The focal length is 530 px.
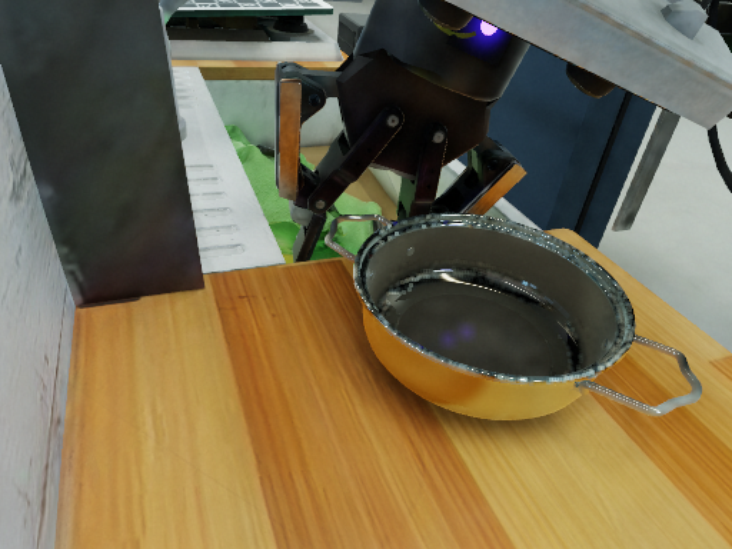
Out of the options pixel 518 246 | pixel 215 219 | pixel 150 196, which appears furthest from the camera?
pixel 215 219

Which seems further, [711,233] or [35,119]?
[711,233]

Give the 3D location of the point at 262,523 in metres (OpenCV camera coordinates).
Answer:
(-0.027, 0.066, 0.141)

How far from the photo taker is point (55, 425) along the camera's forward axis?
150mm

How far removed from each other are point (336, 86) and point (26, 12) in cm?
13.4

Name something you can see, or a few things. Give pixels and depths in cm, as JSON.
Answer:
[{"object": "pot", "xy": [469, 305], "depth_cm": 22.7}]

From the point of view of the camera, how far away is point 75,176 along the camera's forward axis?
177 mm

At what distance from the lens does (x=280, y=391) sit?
0.589 feet

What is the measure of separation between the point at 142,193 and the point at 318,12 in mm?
408

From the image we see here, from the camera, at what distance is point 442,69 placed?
0.226 meters

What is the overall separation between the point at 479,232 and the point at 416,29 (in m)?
0.089

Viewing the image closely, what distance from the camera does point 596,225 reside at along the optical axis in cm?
107.6

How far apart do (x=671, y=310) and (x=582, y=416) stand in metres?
0.092

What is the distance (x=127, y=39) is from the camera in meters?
0.160

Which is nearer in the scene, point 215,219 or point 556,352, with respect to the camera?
point 556,352

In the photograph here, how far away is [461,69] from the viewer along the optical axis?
8.93 inches

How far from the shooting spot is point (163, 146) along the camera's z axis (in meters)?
0.181

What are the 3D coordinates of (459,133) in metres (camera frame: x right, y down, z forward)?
(0.048, -0.072, 0.272)
